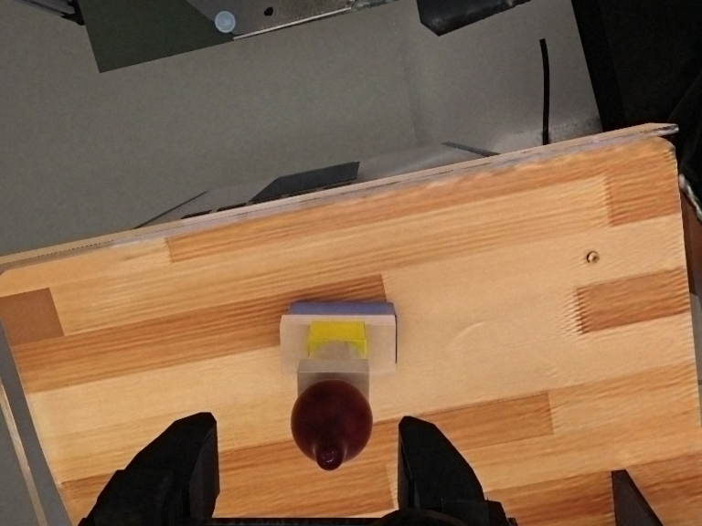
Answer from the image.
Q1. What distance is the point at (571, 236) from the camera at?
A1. 37.1cm

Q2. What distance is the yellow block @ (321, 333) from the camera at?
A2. 31.6cm

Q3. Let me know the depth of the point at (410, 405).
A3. 39.4cm

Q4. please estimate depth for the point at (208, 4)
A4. 31.3cm

